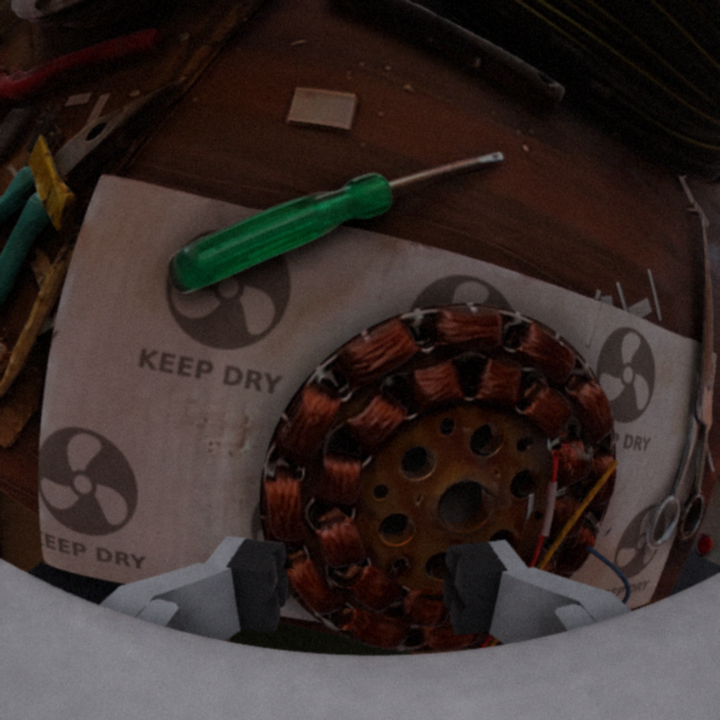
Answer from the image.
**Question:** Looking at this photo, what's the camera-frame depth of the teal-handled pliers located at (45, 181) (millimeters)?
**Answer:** 97 mm.

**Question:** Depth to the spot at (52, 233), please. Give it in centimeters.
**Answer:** 11.4 cm.

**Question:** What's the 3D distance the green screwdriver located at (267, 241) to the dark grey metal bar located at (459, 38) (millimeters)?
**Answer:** 130 mm.

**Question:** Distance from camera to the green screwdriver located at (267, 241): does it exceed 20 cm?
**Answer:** No.

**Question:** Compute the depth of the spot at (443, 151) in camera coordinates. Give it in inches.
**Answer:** 5.1 in.

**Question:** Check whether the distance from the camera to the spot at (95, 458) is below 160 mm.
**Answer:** Yes.

